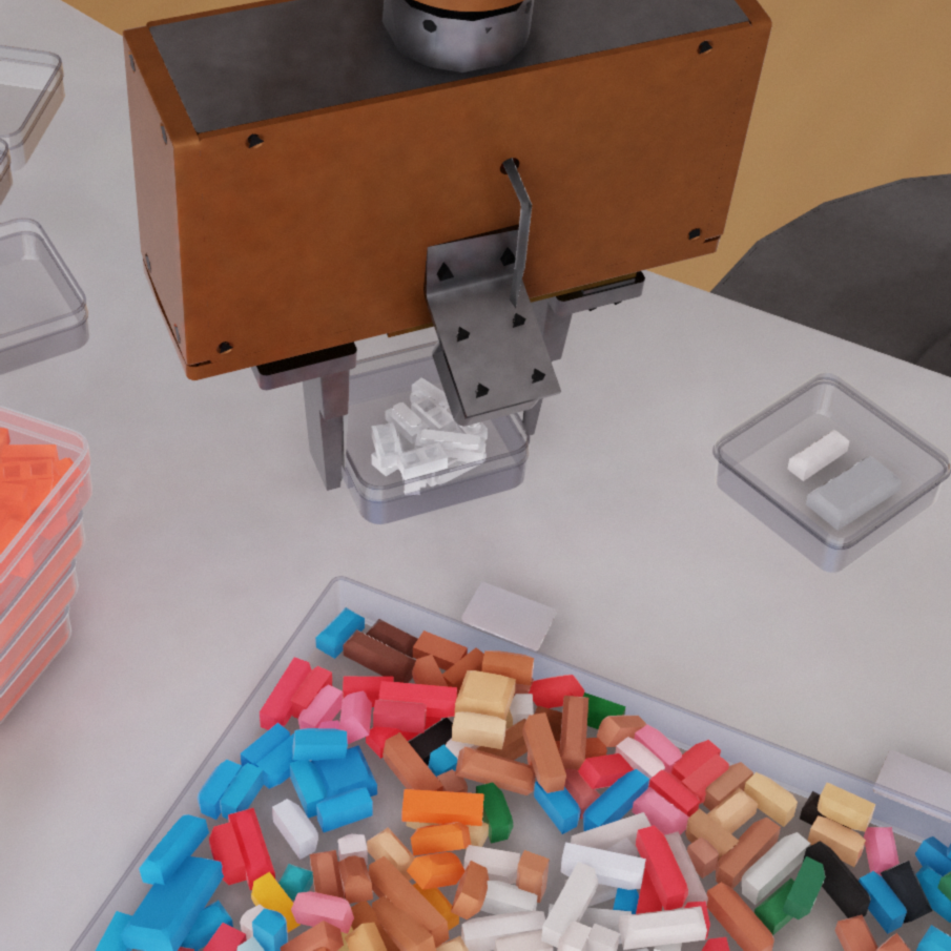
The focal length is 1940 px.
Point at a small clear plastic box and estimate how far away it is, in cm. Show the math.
Location: (838, 475)
Edges: (757, 411), (902, 526)
Apparent span = √((902 - 757)² + (526 - 411)²) = 185 px
True span ≈ 5.8 cm
Distance from the camera = focal length × true span / apparent span = 1940 × 5.8 / 185 = 60.8 cm
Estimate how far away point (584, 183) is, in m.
0.51
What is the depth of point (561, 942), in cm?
48.5
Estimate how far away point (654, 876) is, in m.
0.50
